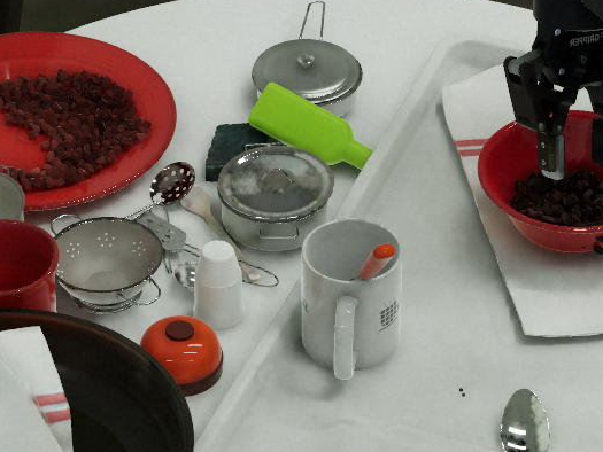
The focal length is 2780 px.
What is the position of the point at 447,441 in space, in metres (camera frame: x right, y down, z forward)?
(0.114, 0.169, 2.183)

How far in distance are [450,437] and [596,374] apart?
14.1 cm

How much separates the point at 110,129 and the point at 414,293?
341 millimetres

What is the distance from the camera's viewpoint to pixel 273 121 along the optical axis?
2.450 meters

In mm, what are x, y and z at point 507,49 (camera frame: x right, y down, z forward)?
(189, -162, 2544)

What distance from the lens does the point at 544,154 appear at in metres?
2.155

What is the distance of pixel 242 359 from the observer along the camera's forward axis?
89.06 inches

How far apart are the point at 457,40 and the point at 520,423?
49.4 cm

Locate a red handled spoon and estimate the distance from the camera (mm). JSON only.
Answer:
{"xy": [531, 422], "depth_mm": 2183}

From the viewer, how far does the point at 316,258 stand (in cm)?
225.1

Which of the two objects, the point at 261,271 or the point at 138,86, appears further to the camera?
the point at 138,86

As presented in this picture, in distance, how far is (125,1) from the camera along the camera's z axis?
3.906m

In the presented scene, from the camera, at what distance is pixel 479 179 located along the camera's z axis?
2342 mm

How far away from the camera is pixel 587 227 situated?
2291 mm

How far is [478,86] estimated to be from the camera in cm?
250.8

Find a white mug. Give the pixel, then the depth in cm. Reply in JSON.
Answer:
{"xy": [333, 313], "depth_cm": 220.7}

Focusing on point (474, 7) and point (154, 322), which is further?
point (474, 7)

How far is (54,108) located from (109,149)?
0.072 meters

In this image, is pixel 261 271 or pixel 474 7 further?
pixel 474 7
